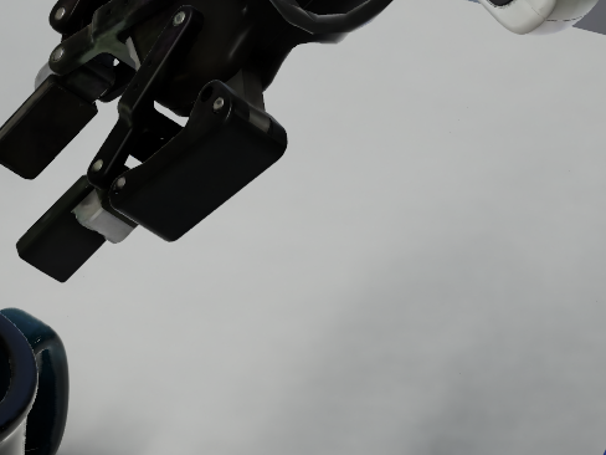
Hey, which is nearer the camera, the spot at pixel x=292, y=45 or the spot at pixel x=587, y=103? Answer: The spot at pixel x=292, y=45 is nearer the lens.
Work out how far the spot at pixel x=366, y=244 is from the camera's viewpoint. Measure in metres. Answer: Approximately 1.63 metres.
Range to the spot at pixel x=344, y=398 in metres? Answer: About 1.54 metres from the camera.
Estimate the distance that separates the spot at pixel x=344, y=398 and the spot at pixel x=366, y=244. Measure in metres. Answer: 0.11 metres or so.
